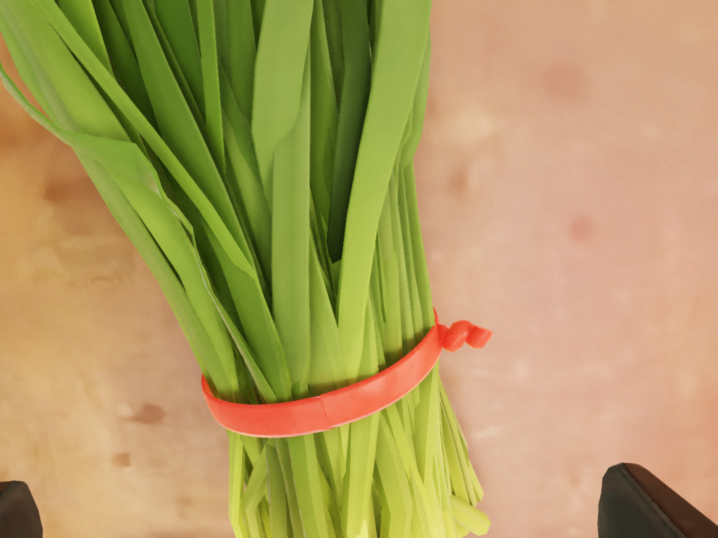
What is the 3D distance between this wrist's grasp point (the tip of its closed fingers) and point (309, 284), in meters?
0.061

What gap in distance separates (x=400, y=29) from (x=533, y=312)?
0.130 m

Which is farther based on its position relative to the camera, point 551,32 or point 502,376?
point 502,376

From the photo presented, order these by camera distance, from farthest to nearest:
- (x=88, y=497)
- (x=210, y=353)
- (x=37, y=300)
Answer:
(x=88, y=497) → (x=37, y=300) → (x=210, y=353)

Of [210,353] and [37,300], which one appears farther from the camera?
[37,300]

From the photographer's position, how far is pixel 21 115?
0.630 feet

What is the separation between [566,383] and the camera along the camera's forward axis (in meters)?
0.235

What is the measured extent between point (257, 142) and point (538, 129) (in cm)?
10.7

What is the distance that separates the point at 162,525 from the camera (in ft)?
0.814

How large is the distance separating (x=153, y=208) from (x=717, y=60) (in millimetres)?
183

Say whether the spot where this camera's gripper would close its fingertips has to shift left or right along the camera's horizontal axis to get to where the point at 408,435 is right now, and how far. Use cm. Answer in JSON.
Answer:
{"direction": "right", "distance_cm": 2.0}

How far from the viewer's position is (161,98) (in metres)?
0.136

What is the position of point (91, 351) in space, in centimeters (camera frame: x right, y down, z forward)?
(-9.8, 3.0, 22.1)

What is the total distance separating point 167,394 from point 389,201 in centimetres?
12.5

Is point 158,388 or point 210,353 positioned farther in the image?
point 158,388

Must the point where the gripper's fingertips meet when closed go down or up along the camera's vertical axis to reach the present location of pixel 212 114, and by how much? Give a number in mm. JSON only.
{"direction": "up", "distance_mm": 72}

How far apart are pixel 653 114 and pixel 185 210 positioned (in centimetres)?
15.5

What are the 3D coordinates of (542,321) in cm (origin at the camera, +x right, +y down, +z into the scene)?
(6.9, 2.0, 22.6)

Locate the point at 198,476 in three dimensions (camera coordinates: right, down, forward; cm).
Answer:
(-6.4, 8.3, 24.1)

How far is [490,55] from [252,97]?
91 mm

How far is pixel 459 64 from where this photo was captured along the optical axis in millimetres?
194

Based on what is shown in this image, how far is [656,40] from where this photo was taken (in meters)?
0.194

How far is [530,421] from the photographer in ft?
0.787

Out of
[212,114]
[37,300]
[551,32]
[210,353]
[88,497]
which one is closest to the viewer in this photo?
[212,114]

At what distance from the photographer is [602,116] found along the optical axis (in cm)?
20.1

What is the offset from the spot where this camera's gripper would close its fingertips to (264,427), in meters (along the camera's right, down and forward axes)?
(-0.019, 0.005, 0.060)

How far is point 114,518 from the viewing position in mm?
246
